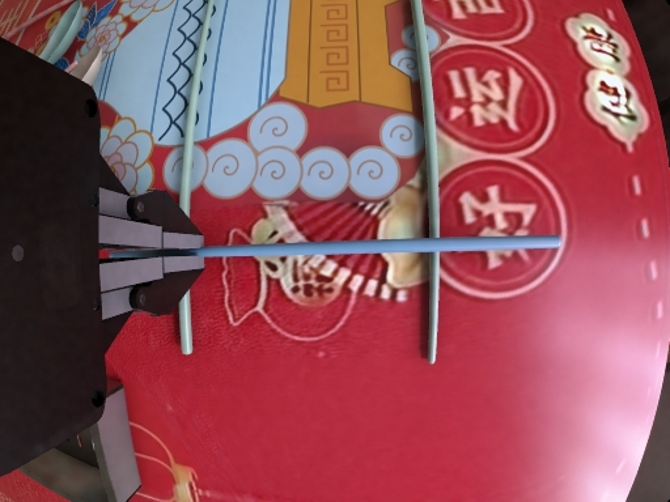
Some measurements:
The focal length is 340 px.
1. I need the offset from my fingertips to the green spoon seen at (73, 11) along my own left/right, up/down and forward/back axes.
left: 5.3 inches / up: 7.7 inches / forward: 0.3 inches
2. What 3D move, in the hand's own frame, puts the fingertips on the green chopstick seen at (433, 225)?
right: 4.8 inches / up: 0.5 inches / forward: 0.6 inches
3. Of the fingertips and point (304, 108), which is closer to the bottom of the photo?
the fingertips
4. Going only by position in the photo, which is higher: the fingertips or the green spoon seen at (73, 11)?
the green spoon seen at (73, 11)
